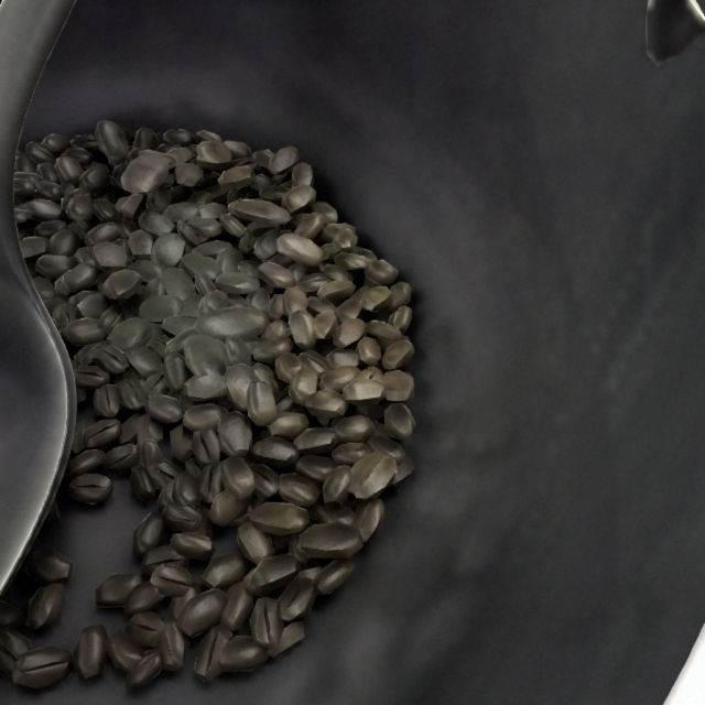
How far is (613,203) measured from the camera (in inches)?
4.06

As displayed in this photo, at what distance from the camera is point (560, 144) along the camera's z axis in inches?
4.86

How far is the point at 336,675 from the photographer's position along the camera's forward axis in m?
0.12

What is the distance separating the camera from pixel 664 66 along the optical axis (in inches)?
3.46

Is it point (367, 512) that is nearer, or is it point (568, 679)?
point (568, 679)

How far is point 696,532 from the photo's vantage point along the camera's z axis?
42 mm

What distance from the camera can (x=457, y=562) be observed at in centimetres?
12.2

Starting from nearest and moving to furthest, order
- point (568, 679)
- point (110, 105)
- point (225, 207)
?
point (568, 679)
point (225, 207)
point (110, 105)

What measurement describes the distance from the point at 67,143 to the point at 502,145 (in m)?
0.14

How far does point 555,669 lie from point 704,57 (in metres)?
0.08

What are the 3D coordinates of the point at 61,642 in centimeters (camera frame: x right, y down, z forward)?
(-6.2, 6.2, 12.5)

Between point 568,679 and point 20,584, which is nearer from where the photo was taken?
point 568,679

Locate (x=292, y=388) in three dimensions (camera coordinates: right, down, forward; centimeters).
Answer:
(-1.5, 0.9, 14.6)

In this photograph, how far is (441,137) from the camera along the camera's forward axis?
17.1cm

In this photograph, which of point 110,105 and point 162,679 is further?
point 110,105

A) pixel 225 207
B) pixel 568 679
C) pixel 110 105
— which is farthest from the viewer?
pixel 110 105

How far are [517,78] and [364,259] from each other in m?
0.06

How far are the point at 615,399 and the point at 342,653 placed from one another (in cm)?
7.6

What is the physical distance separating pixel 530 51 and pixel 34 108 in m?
0.17

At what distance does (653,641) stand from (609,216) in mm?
84

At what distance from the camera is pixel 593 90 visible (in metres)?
0.11

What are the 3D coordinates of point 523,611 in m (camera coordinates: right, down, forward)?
(0.024, 0.036, 0.082)

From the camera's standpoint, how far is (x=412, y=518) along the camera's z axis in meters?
0.14
